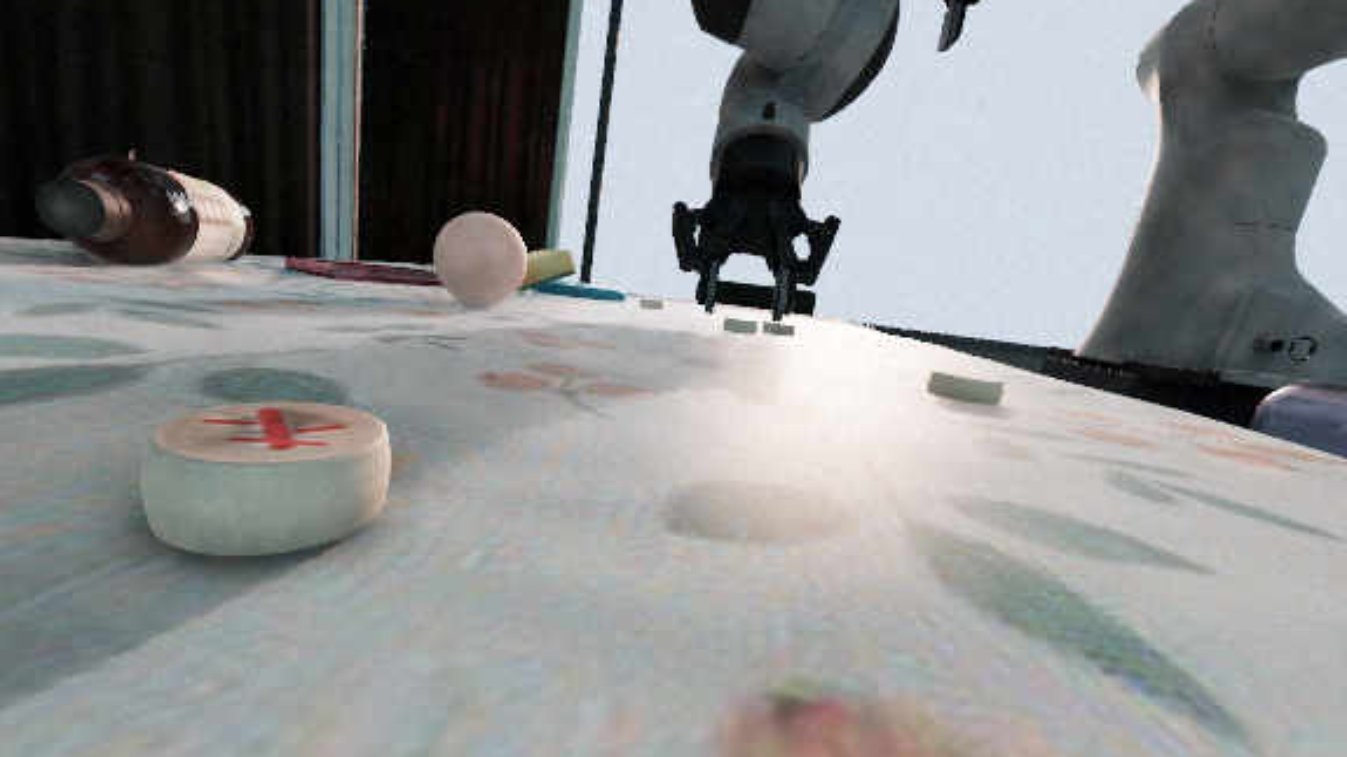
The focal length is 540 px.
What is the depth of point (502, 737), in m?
0.04
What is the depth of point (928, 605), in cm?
6.2
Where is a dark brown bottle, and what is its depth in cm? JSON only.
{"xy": [212, 230], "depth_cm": 37.4}
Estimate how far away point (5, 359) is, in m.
0.11
